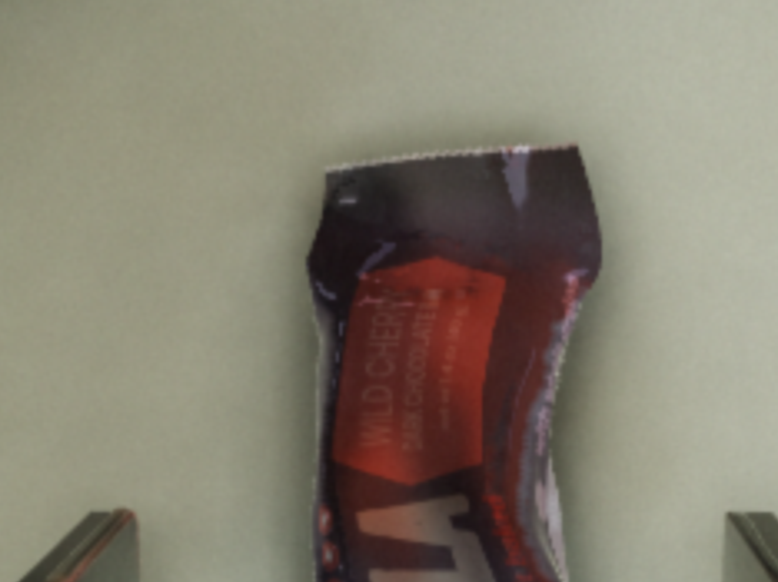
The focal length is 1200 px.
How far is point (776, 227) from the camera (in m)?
0.238
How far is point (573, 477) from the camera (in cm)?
21.6
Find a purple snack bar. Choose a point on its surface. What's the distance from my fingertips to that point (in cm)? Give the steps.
Where the fingertips would meet: pixel (435, 547), depth ≈ 19.0 cm
Purple snack bar: pixel (403, 483), depth ≈ 19.8 cm
Forward = object depth - fingertip depth = 19.8 - 19.0 = 0.8 cm
Right of the fingertips ≈ -0.5 cm
Down from the fingertips ≈ -0.9 cm
Total distance = sqrt(forward^2 + right^2 + down^2) = sqrt(0.8^2 + (-0.5)^2 + (-0.9)^2) = 1.3 cm
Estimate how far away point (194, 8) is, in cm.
25.9
